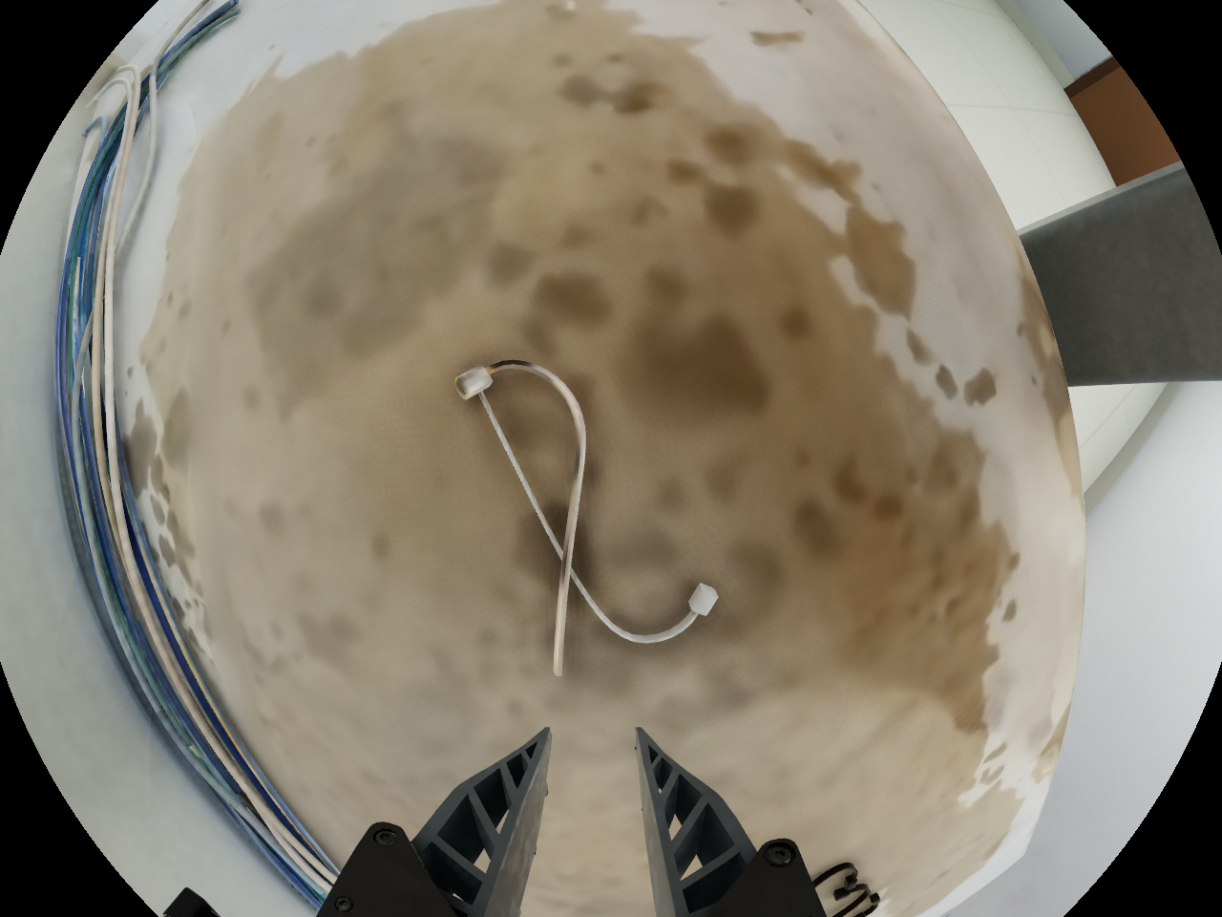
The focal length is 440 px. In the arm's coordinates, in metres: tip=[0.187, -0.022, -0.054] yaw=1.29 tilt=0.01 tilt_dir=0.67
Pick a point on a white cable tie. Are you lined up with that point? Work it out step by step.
White cable tie: pixel (699, 601)
Spot straight below the gripper: (597, 680)
Error right in the picture ≈ 0.035 m
Error up in the picture ≈ 0.036 m
Picture right, in the arm's axes = (cos(yaw), sin(yaw)) = (cos(1.29), sin(1.29)) = (0.277, 0.961)
Picture up, in the arm's axes = (-sin(yaw), cos(yaw)) = (-0.961, 0.277)
Move = error right × picture right + error up × picture up = 0.035 × (0.277, 0.961) + 0.036 × (-0.961, 0.277) = (-0.025, 0.044) m
Target = tip + move = (0.187, -0.022) + (-0.025, 0.044) = (0.162, 0.022) m
Distance to move = √((-0.025)² + 0.044²) = 0.051 m
Lined up (within 0.02 m)? 0.051 ≥ 0.02, so no
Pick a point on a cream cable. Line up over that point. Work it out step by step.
Cream cable: pixel (157, 636)
Spot straight below the gripper: (597, 680)
Error right in the picture ≈ -0.248 m
Error up in the picture ≈ -0.015 m, ignoring height (the point only appears above the landing spot because of the viewpoint)
Picture right, in the arm's axes = (cos(yaw), sin(yaw)) = (cos(1.29), sin(1.29)) = (0.277, 0.961)
Picture up, in the arm's axes = (-sin(yaw), cos(yaw)) = (-0.961, 0.277)
Move = error right × picture right + error up × picture up = -0.248 × (0.277, 0.961) + (-0.015) × (-0.961, 0.277) = (-0.054, -0.242) m
Target = tip + move = (0.187, -0.022) + (-0.054, -0.242) = (0.133, -0.264) m
Distance to move = √((-0.054)² + (-0.242)²) = 0.248 m
Lined up before the move (within 0.02 m)? 0.248 ≥ 0.02, so no
